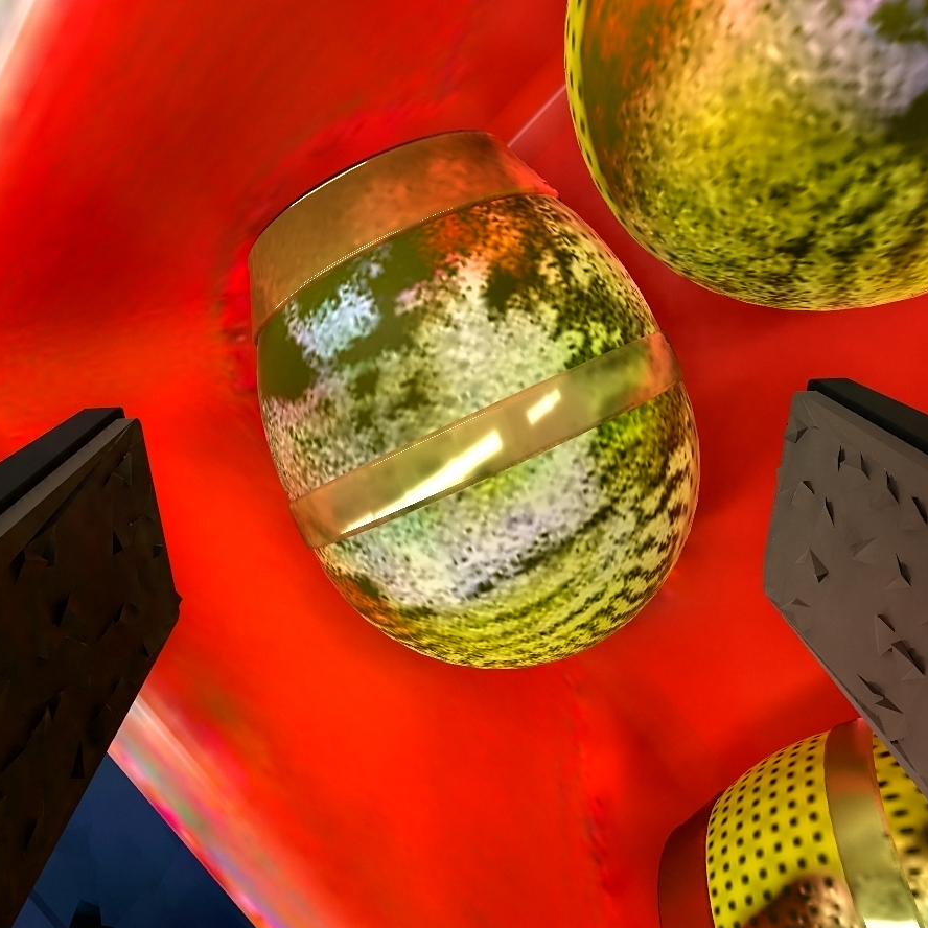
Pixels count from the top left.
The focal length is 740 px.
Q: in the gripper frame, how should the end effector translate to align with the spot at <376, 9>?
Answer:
left by 0.9 cm / up by 5.0 cm
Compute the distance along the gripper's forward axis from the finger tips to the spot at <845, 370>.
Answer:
approximately 2.7 cm
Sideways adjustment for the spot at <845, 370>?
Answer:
right by 5.5 cm
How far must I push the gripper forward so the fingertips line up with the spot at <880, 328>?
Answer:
approximately 2.6 cm
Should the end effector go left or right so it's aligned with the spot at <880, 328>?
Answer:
right
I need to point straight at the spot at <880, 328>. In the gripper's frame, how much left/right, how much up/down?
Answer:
right by 5.8 cm / up by 1.4 cm
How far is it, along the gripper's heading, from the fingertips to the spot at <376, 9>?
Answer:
approximately 1.5 cm
